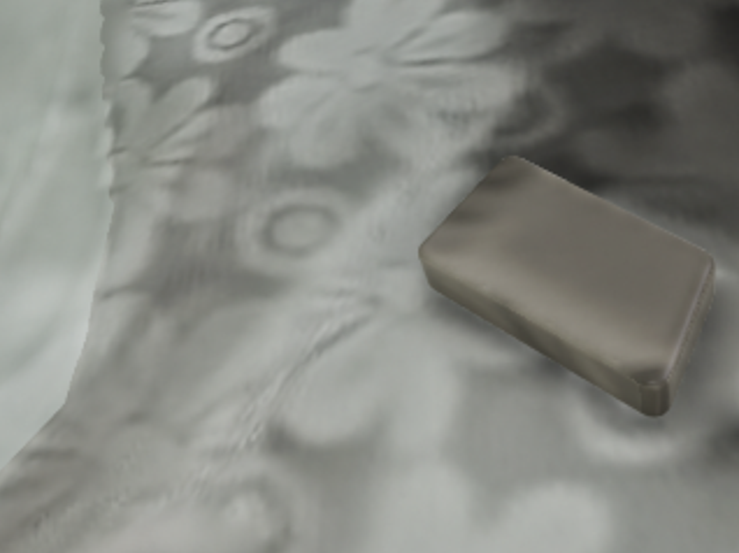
Input: What would you say the width of the small gray box at [607, 286] is, in m? A rough figure will do.
Output: 0.04 m
Input: Along the viewing direction, how far away is the small gray box at [607, 286], in m? A rough figure will do.
Output: 0.20 m
